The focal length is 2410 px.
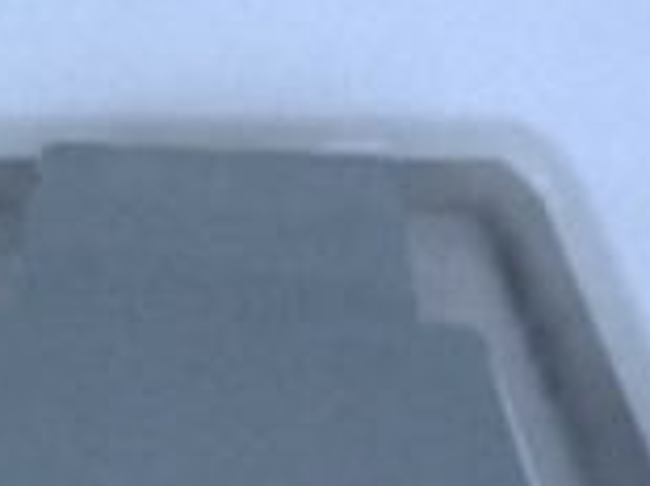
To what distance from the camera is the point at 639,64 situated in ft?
0.399

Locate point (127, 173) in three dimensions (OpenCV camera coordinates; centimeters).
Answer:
(-1.0, -0.3, 11.8)

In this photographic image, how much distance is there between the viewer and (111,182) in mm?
117

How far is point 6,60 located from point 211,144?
0.038 ft

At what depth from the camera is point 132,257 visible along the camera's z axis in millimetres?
112

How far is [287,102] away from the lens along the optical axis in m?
0.122

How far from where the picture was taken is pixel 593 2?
0.400ft

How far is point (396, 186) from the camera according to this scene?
0.118 meters

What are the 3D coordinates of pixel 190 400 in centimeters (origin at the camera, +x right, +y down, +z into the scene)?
(-0.6, 0.7, 10.3)

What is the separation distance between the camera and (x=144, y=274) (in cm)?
11.1

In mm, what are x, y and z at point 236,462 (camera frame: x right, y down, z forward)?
(-4, 9, 101)

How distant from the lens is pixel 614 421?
122 millimetres

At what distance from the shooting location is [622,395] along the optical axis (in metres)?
0.120
